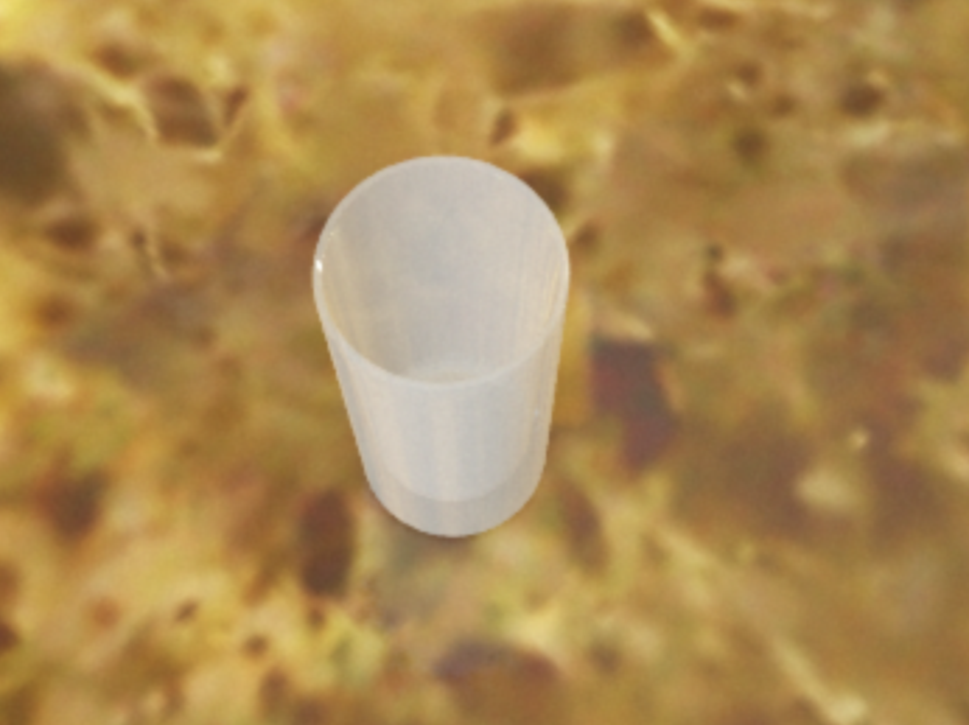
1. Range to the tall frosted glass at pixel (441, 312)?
Roughly 73.8cm from the viewpoint.
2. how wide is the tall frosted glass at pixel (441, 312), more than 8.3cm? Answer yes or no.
No.
